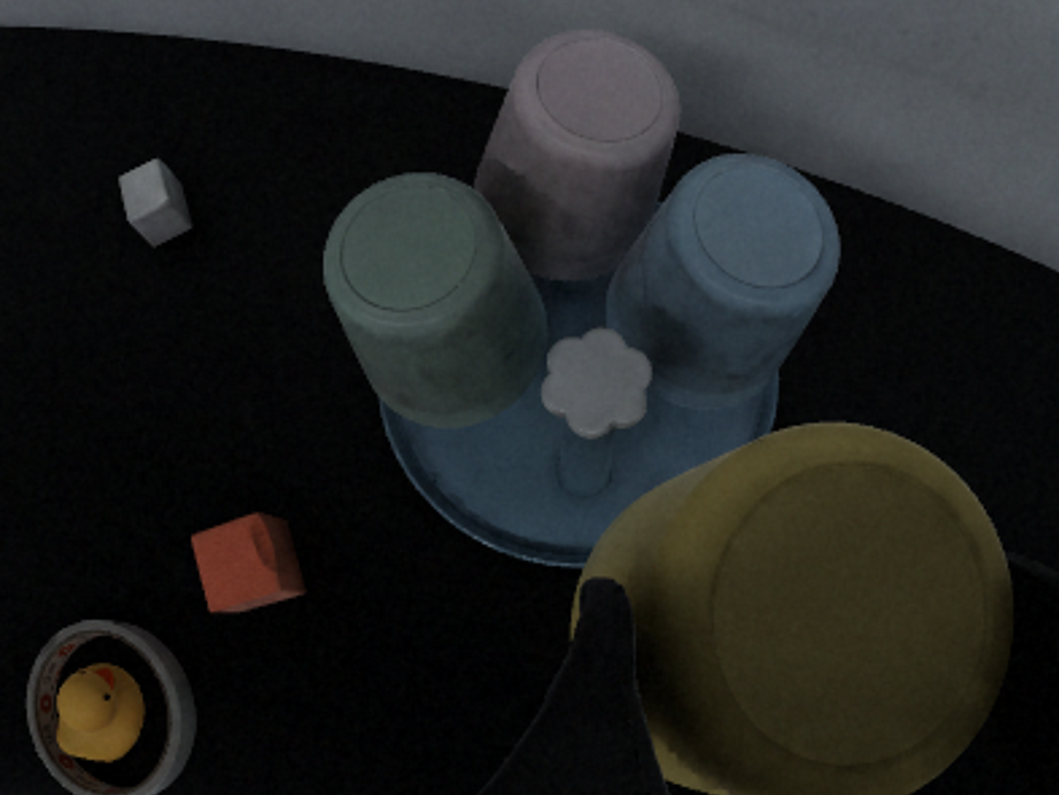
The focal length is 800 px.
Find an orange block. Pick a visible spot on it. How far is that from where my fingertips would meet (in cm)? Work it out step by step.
Where the fingertips would meet: pixel (818, 620), depth: about 11.5 cm
Orange block: pixel (260, 572), depth: about 31.8 cm
Ahead = object depth - fingertip depth = 31.8 - 11.5 = 20.3 cm
Right of the fingertips: about -15.2 cm
Down from the fingertips: about 2.6 cm
Straight-line distance = sqrt(ahead^2 + right^2 + down^2) = sqrt(20.3^2 + (-15.2)^2 + 2.6^2) = 25.5 cm
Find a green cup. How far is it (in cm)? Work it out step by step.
Position in the image: (445, 348)
Edge pixels: (350, 342), (519, 257)
Size in pixels = sqrt((519 - 350)^2 + (342 - 257)^2) = 189 px
Real size: about 6.1 cm
Depth = focal length * real size / size in pixels = 800 * 6.1 / 189 = 25.8 cm
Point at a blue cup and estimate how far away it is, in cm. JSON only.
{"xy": [758, 287], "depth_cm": 22.1}
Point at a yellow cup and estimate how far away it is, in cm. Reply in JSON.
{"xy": [790, 677], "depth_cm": 9.7}
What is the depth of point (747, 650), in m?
0.098
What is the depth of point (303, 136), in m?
0.405
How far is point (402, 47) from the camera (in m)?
0.396
